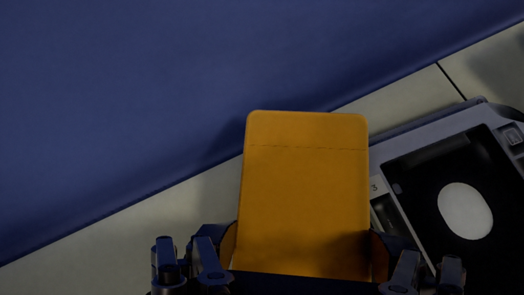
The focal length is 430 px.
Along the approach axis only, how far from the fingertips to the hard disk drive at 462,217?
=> 31 millimeters.
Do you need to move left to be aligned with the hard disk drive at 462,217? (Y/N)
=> N.
